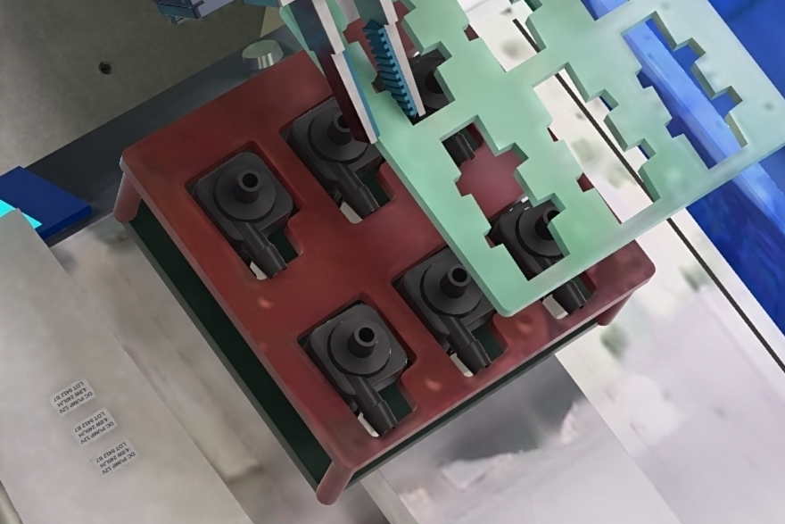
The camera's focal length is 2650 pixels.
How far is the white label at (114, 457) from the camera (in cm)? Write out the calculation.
Real span ≈ 2.3 cm
Opposite edges: (96, 469), (132, 446)
Span in the image = √((132 − 96)² + (469 − 446)²) = 43 px
Distance from the camera = focal length × real span ÷ span in the image = 2650 × 2.3 ÷ 43 = 141.7 cm
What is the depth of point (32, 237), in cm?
142.3
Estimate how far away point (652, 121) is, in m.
1.322
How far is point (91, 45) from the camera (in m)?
2.184
